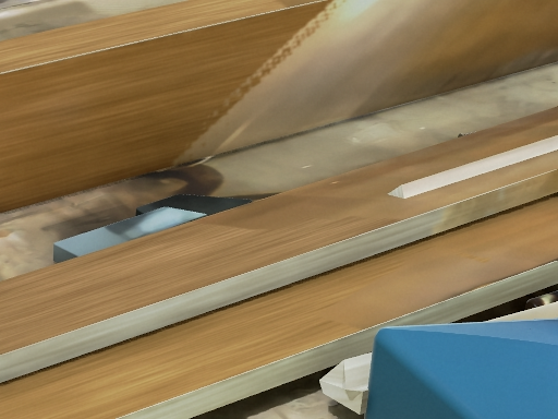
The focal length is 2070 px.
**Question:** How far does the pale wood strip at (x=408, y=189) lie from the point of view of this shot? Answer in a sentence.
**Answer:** Judging by eye, the pale wood strip at (x=408, y=189) is 1.54 metres from the camera.

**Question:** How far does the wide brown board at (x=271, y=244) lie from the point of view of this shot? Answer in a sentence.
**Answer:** Judging by eye, the wide brown board at (x=271, y=244) is 1.46 metres from the camera.

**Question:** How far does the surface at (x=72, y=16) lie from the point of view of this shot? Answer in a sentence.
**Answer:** Judging by eye, the surface at (x=72, y=16) is 1.81 metres from the camera.

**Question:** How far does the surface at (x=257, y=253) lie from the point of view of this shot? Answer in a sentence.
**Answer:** Judging by eye, the surface at (x=257, y=253) is 1.45 metres from the camera.

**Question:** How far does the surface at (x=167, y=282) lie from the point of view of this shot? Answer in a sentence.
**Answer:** Judging by eye, the surface at (x=167, y=282) is 1.41 metres from the camera.

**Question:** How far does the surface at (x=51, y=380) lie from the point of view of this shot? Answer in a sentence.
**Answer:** Judging by eye, the surface at (x=51, y=380) is 1.33 metres from the camera.

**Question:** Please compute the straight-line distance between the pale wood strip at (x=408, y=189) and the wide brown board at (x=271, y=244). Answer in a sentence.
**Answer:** The real-world distance between the pale wood strip at (x=408, y=189) and the wide brown board at (x=271, y=244) is approximately 0.13 metres.

